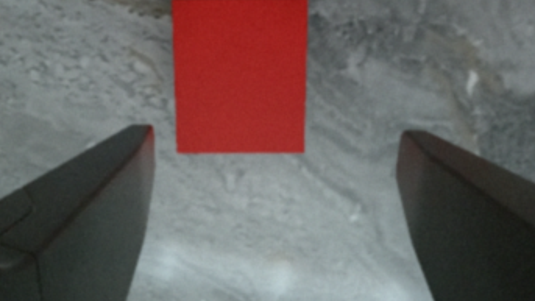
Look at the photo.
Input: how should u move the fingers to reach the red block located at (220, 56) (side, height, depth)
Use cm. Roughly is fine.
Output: Should be 1 centimeter to the left, 1 centimeter up and 3 centimeters forward.
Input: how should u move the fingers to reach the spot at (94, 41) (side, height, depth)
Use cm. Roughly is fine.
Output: Should be 5 centimeters to the left, 0 centimeters up and 6 centimeters forward.
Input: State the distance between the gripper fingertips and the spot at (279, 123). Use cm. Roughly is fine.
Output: 3 centimeters in a straight line.
